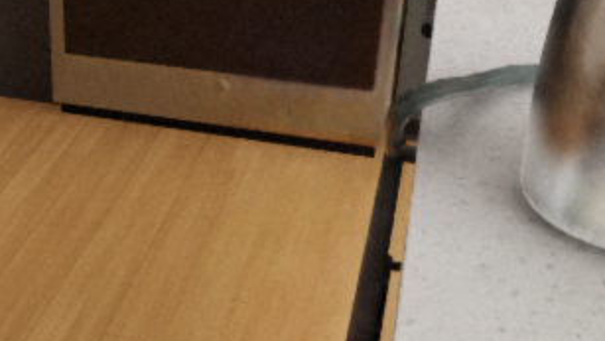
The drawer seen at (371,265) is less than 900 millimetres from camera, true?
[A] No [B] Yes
B
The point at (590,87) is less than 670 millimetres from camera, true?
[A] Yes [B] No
A
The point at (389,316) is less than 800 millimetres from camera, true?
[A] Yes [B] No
B
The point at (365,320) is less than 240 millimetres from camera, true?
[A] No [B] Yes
A
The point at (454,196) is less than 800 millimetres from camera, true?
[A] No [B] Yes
B
